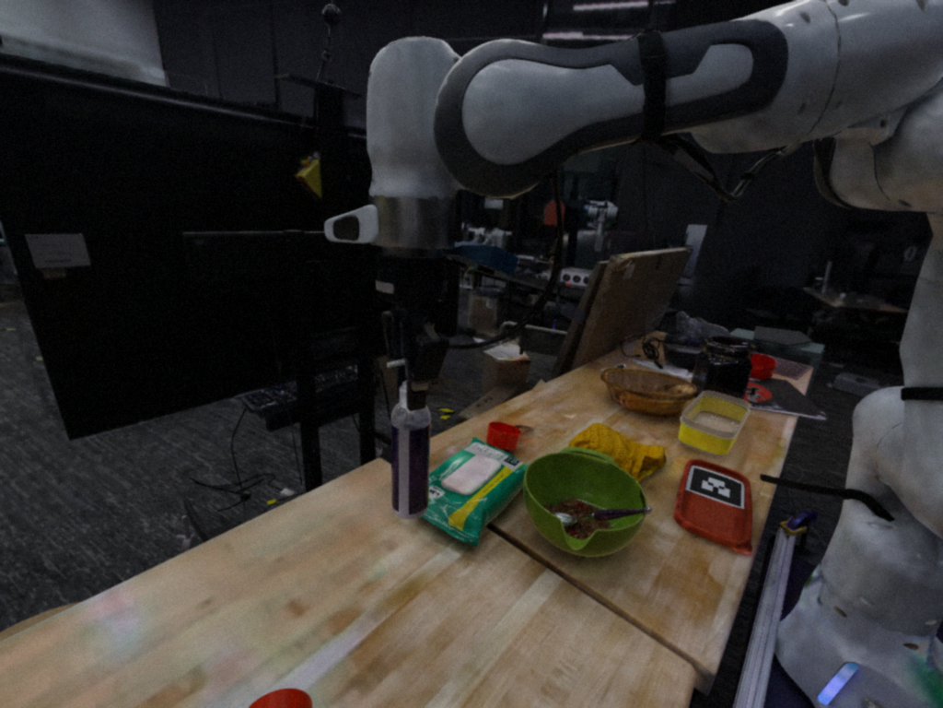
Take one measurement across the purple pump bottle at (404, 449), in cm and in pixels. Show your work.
Actual span: about 4.7 cm
Edges: (391, 449), (430, 449)
Apparent span = 430 - 391 = 39 px
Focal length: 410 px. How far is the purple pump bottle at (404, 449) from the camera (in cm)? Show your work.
Depth = focal length * actual span / apparent span = 410 * 4.7 / 39 = 49.4 cm
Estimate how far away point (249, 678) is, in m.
0.432
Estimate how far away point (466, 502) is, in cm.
65.1
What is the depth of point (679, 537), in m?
0.670
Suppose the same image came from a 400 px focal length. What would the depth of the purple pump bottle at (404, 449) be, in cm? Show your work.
Depth = focal length * actual span / apparent span = 400 * 4.7 / 39 = 48.2 cm
